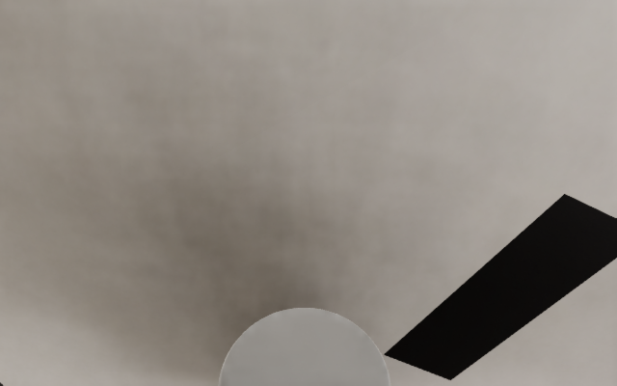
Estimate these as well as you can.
Seen from the camera, which is farther off, pixel (343, 232) or pixel (579, 51)? pixel (343, 232)
Where along the depth axis is pixel (229, 118), counting from the camera? 117 millimeters
Length of the straight line joining pixel (343, 232) and pixel (545, 242)? 56 millimeters
How far does pixel (74, 212) lie from the point of view of this shot? 141 millimeters
How far away does pixel (523, 147) sit from the point where this was shot? 114 millimeters
